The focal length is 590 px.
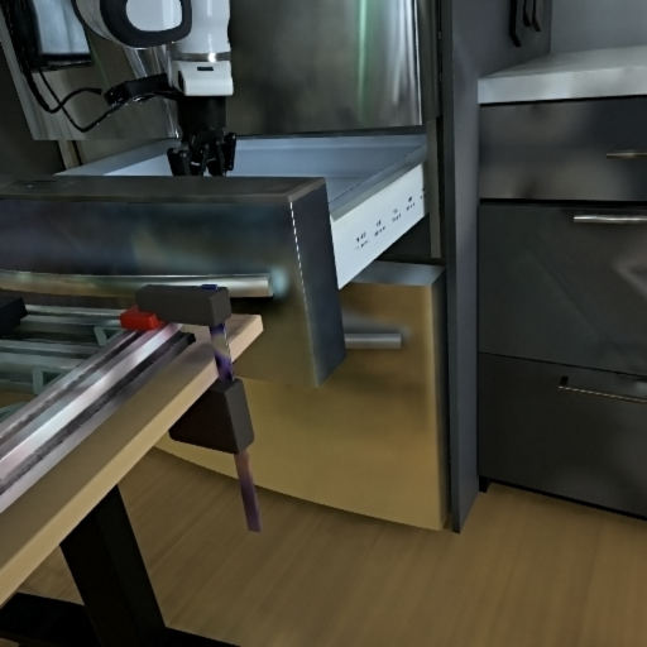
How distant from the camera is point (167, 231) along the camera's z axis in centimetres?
70.1

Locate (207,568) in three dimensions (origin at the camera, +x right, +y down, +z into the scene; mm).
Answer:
(-248, 524, 1263)

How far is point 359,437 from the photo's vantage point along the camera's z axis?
118.9 cm

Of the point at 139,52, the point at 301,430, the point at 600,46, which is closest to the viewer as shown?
the point at 139,52

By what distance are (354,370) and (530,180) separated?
0.46 m

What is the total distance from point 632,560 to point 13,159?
166.0cm

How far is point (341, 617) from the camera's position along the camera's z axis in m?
1.12

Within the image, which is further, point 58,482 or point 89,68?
point 89,68

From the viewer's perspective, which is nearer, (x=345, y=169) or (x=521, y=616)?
(x=521, y=616)

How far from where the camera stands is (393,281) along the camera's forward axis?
39.72 inches

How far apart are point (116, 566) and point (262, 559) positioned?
498mm

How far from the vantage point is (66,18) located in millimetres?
1160

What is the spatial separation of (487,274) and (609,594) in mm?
638

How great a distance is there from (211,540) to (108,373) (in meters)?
0.97

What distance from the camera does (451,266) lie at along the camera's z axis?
1.01m

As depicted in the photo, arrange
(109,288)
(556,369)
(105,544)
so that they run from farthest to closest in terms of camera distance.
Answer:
1. (556,369)
2. (105,544)
3. (109,288)

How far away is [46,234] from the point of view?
808 millimetres

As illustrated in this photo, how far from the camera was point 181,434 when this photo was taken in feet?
1.93

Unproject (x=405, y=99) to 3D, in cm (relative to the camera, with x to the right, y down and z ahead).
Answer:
(11.8, -32.4, 85.1)

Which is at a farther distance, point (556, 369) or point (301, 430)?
point (301, 430)

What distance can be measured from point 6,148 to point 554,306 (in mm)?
1324

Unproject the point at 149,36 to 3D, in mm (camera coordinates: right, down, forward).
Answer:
(-215, -356, 731)

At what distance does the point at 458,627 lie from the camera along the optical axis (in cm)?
107.3
